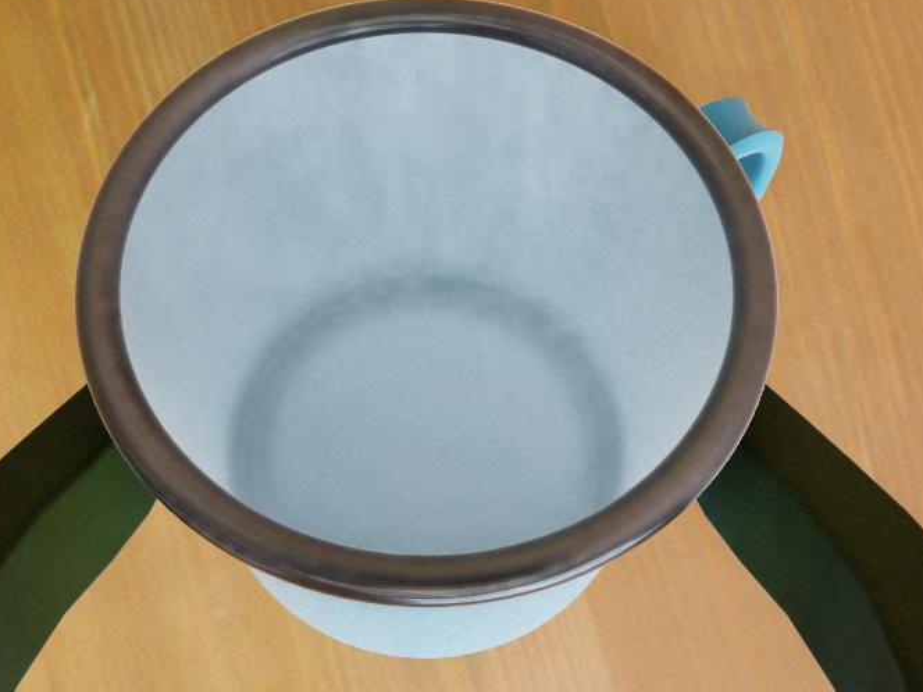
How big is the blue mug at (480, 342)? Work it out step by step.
True span ≈ 8.6 cm
Edges: (105, 176), (731, 454)
Apparent span = √((731 − 105)² + (454 − 176)²) = 685 px
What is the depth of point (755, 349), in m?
0.114
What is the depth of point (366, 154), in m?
0.167
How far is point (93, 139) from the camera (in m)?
0.243
